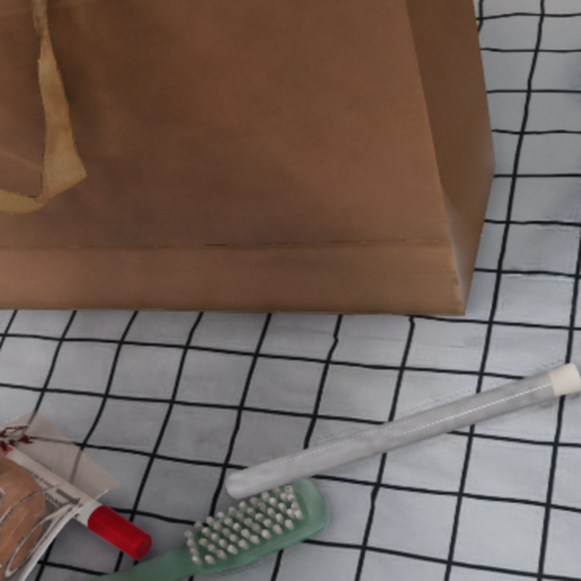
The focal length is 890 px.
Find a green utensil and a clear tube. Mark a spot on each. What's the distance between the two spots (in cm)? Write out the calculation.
Green utensil: at (259, 539), depth ≈ 49.4 cm
Clear tube: at (450, 417), depth ≈ 49.9 cm
Difference across the image ≈ 12.7 cm
Depth difference = 49.9 - 49.4 = 0.5 cm
Total distance = √(difference across the image² + depth difference²) = √(12.7² + 0.5²) = 12.7 cm
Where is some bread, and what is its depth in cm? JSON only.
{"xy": [50, 476], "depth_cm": 50.9}
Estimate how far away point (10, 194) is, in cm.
45.4
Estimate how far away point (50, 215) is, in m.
0.526
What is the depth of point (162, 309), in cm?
60.1
